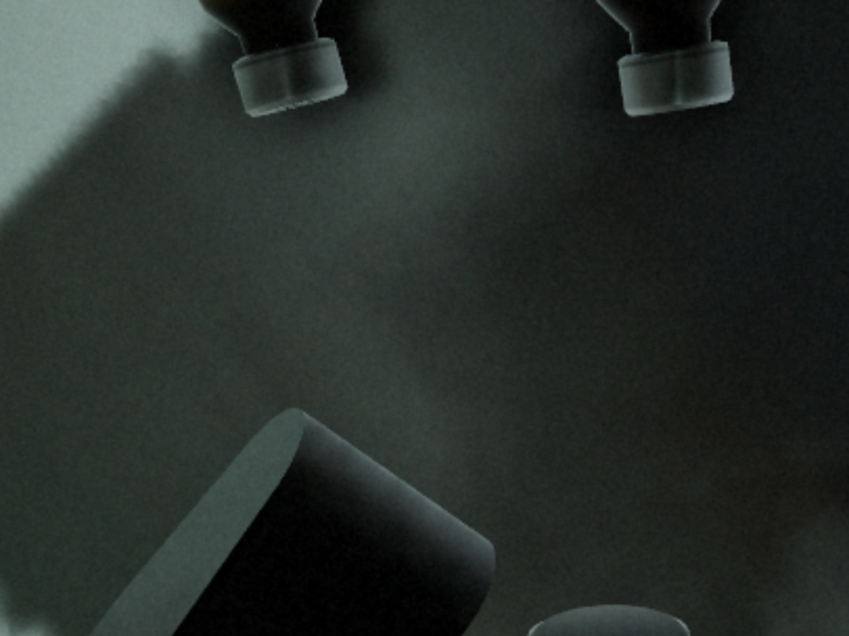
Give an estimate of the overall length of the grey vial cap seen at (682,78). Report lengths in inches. approx. 0.5 inches
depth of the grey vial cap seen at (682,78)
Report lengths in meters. approx. 0.174 meters
